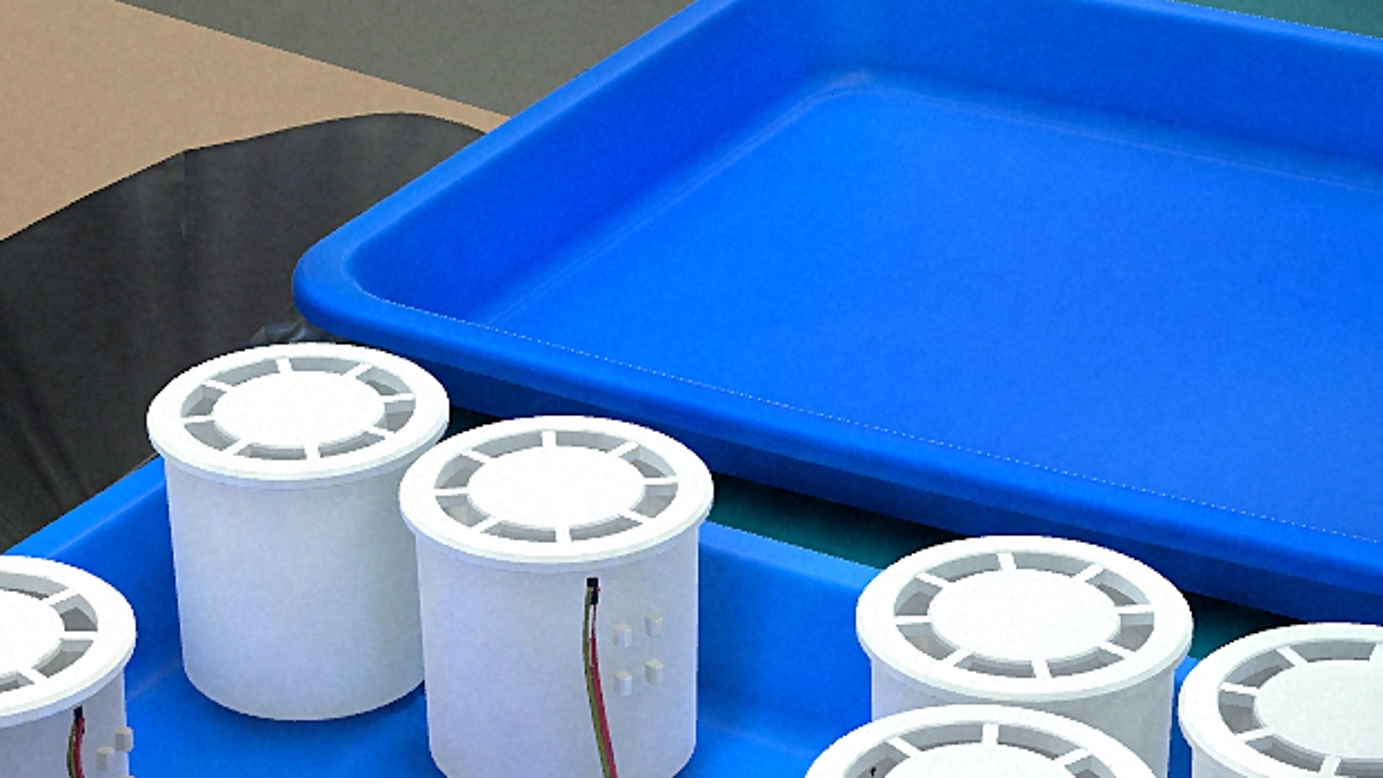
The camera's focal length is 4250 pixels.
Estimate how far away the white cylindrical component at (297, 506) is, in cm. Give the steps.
Actual span ≈ 7.4 cm
Opposite edges: (297, 345), (297, 719)
Apparent span = 719 - 345 = 374 px
Distance = focal length · actual span / apparent span = 4250 · 7.4 / 374 = 84.1 cm
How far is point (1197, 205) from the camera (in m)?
1.014
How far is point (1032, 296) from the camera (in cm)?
96.8
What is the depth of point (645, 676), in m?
0.765
